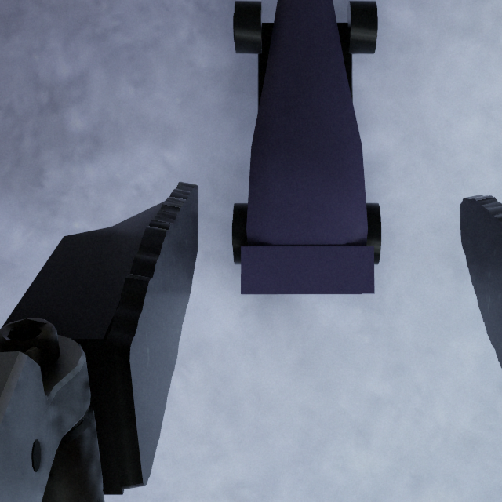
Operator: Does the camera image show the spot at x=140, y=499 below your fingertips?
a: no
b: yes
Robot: b
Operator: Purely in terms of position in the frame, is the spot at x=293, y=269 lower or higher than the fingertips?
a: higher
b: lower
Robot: b
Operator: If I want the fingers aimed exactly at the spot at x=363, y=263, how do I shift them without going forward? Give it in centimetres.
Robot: right 0.8 centimeters, then down 2.0 centimeters
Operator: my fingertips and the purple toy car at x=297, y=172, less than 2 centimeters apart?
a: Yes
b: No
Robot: b
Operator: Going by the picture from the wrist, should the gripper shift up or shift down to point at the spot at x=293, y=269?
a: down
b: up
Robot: a
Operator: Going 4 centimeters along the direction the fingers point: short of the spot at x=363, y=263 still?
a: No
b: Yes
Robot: a
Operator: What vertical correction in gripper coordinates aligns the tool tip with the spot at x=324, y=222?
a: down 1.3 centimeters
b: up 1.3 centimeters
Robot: a
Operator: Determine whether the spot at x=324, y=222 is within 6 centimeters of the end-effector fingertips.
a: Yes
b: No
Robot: a
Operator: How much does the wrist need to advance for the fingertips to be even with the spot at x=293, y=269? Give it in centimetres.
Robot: 1.9 centimeters
